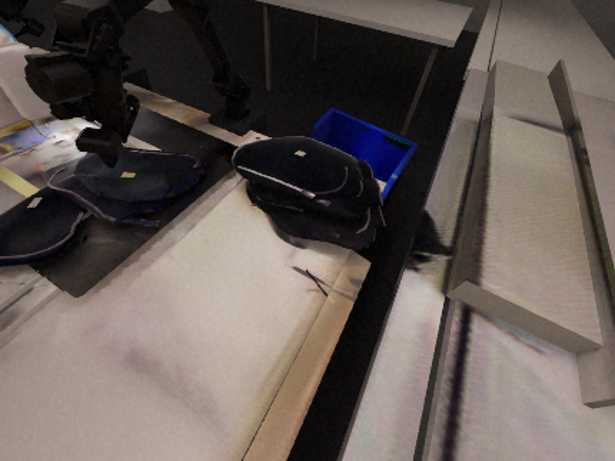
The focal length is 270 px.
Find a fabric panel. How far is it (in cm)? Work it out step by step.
Position in the image: (149, 173)
Edges: (74, 169), (195, 182)
Span in the image = √((195 - 74)² + (182 - 169)²) = 122 px
True span ≈ 29.8 cm
Distance = focal length × true span / span in the image = 270 × 29.8 / 122 = 66.0 cm
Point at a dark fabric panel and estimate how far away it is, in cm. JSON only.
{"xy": [19, 225], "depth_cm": 56.4}
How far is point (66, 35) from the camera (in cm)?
43.1
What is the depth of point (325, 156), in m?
0.688
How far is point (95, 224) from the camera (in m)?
0.602
